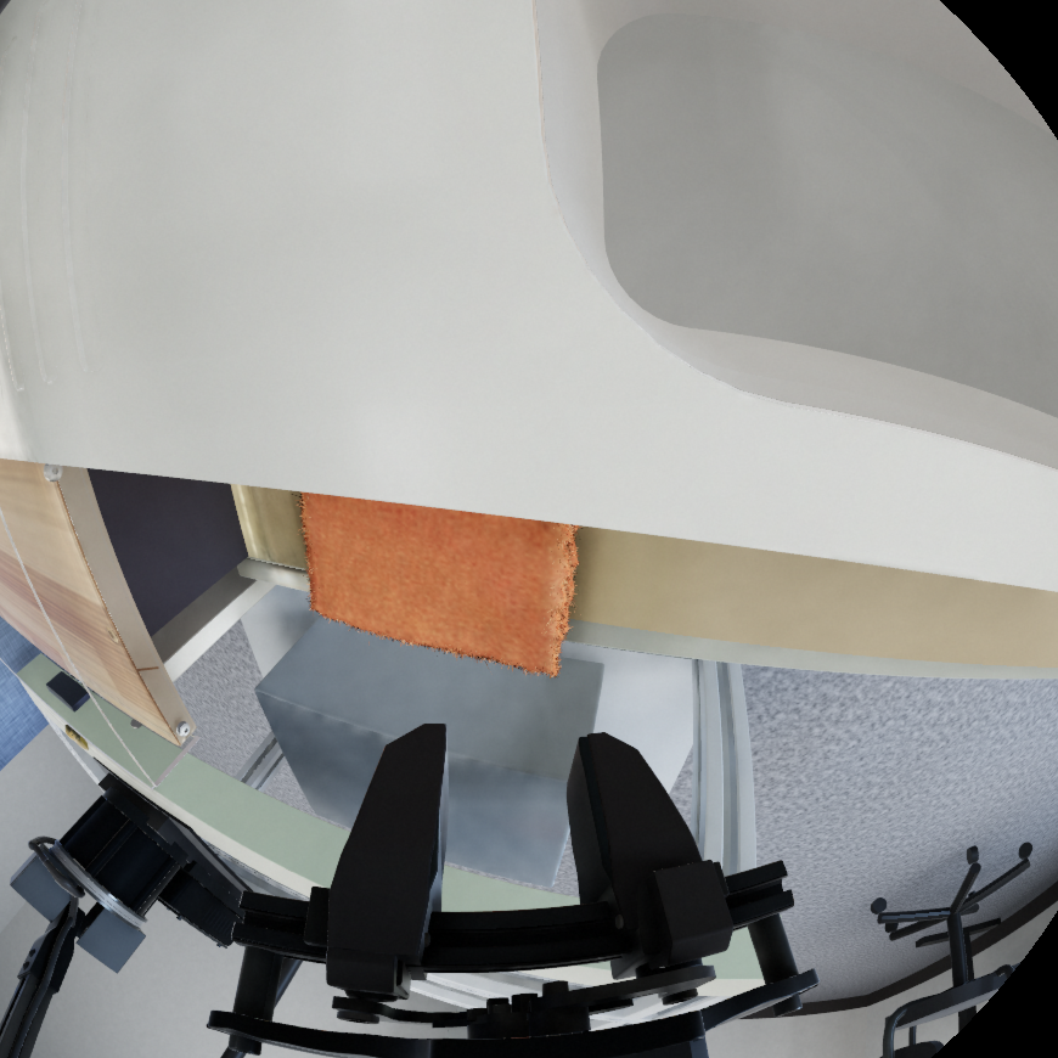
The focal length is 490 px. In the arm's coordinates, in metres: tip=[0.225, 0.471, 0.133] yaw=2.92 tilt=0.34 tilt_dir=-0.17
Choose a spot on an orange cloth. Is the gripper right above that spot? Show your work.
Orange cloth: at (497, 579)
Going straight down, the gripper lands at: (558, 605)
Error right in the image ~ -0.021 m
Error up in the image ~ 0.005 m
Image right, in the arm's axes = (cos(yaw), sin(yaw)) = (cos(2.92), sin(2.92)) = (-0.976, 0.220)
Image up, in the arm's axes = (-sin(yaw), cos(yaw)) = (-0.220, -0.976)
Move = error right * image right + error up * image up = -0.021 * (-0.976, 0.220) + 0.005 * (-0.220, -0.976) = (0.019, -0.009) m
Goal = tip + move = (0.225, 0.471) + (0.019, -0.009) = (0.244, 0.462) m
Distance to move = sqrt(0.019**2 + (-0.009)**2) = 0.021 m
Lined up (within 0.02 m)? 0.021 >= 0.02, so no
